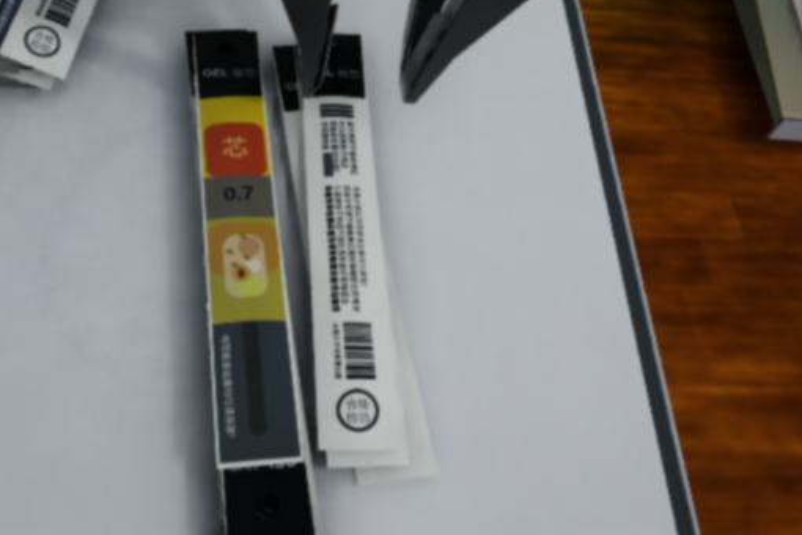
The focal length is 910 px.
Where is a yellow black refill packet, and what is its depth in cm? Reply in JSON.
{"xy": [249, 413], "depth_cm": 28.0}
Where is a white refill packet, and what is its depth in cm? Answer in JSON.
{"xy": [357, 353], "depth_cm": 30.1}
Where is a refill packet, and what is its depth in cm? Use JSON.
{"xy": [390, 472], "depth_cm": 28.7}
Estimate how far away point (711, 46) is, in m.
1.981
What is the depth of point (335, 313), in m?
0.308
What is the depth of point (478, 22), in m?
0.287
